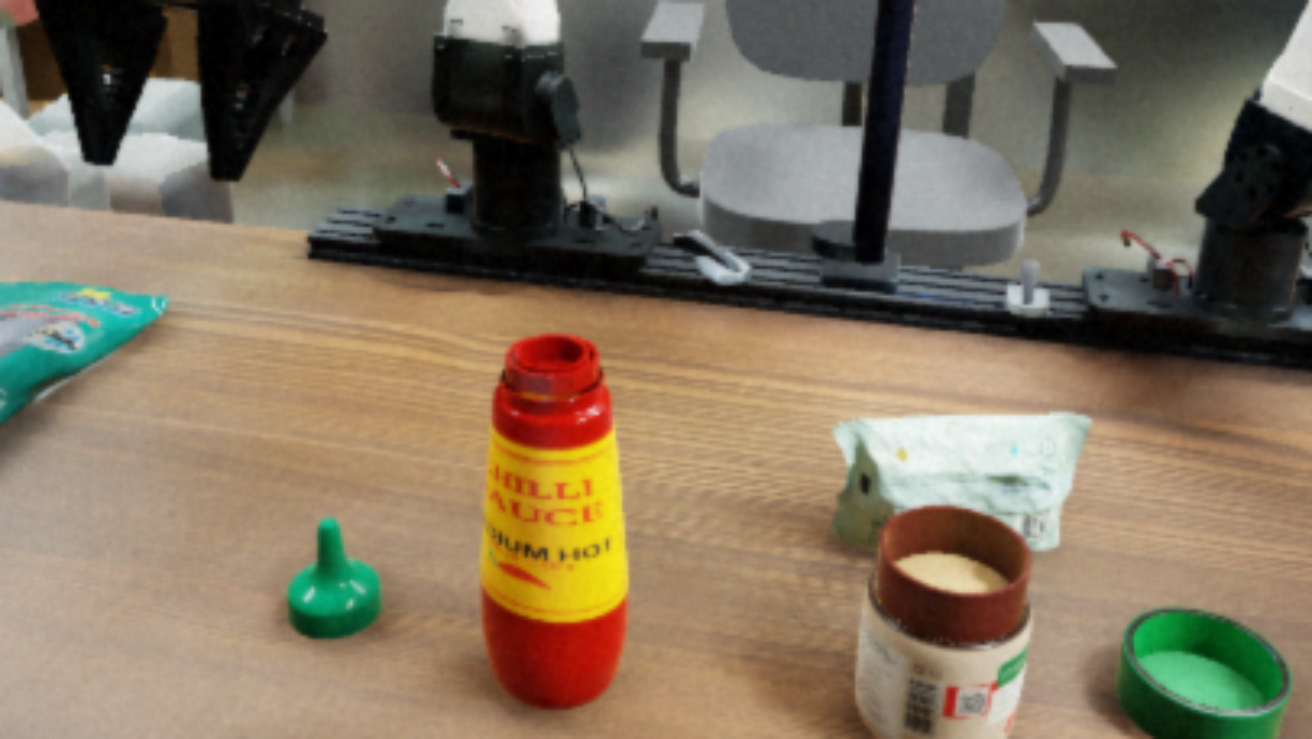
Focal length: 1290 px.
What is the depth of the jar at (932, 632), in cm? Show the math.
Real size: about 6.3 cm
Opposite edges: (862, 624), (1026, 644)
Size in the image = sqrt((1026 - 862)^2 + (644 - 624)^2) = 165 px
Depth = focal length * real size / size in the image = 1290 * 6.3 / 165 = 49.3 cm
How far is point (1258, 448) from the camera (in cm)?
74.9
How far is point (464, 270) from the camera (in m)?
0.92
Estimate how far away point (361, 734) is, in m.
0.51
